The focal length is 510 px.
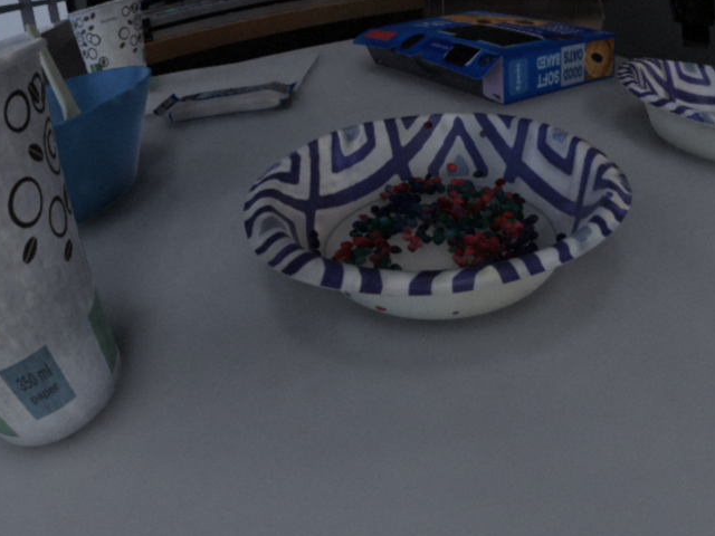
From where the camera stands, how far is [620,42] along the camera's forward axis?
0.71m

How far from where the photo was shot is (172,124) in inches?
16.23

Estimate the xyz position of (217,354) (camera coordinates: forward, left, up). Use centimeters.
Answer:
(17.4, 5.0, -3.1)

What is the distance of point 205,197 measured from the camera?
0.922 feet

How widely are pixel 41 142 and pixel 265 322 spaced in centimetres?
10.1

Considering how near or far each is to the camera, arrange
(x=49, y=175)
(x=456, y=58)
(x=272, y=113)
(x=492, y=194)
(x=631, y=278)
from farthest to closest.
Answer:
(x=272, y=113), (x=456, y=58), (x=492, y=194), (x=631, y=278), (x=49, y=175)

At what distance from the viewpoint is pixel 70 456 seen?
0.457ft

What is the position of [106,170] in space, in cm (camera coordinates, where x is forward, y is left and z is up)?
(26.6, 14.6, 5.4)

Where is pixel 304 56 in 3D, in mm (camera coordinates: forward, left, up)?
(570, 66, 253)

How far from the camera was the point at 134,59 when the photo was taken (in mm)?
481

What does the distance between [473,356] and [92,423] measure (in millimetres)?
129

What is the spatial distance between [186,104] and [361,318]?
31.0cm

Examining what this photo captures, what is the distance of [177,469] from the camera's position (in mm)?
135

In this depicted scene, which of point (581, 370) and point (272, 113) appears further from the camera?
point (272, 113)

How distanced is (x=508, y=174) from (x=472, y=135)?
0.091 feet

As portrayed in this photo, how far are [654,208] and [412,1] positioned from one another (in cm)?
81.1

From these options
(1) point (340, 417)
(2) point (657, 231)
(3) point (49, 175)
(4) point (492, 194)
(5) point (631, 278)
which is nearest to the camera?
(3) point (49, 175)

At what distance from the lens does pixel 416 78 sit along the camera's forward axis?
43.9 centimetres

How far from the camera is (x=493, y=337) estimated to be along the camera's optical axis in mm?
166

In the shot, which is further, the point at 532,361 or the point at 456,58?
the point at 456,58

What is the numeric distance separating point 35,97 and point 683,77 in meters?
0.40

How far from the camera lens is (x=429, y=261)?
203mm

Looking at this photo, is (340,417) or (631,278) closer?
(340,417)
